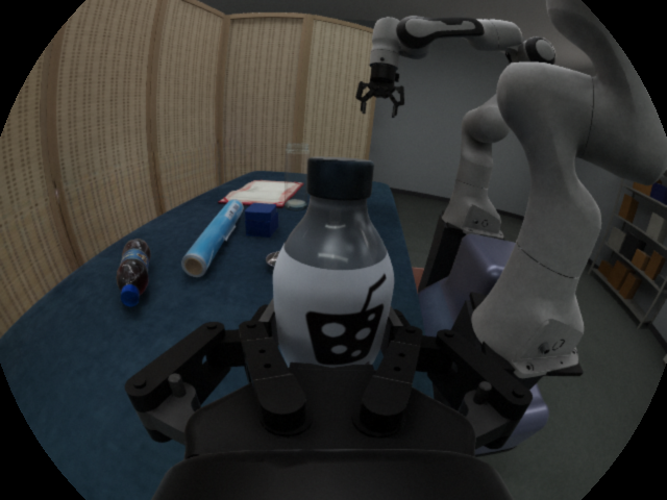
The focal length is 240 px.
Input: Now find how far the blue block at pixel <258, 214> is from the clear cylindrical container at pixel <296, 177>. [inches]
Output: About 7.5in
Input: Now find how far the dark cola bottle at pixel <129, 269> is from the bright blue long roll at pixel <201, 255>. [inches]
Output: About 4.9in
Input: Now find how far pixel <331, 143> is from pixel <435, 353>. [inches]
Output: About 59.2in
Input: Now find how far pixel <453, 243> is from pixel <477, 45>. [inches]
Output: About 25.0in
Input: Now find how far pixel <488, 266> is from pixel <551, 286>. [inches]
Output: About 10.0in
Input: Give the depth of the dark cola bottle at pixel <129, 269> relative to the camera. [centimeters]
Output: About 27.5cm
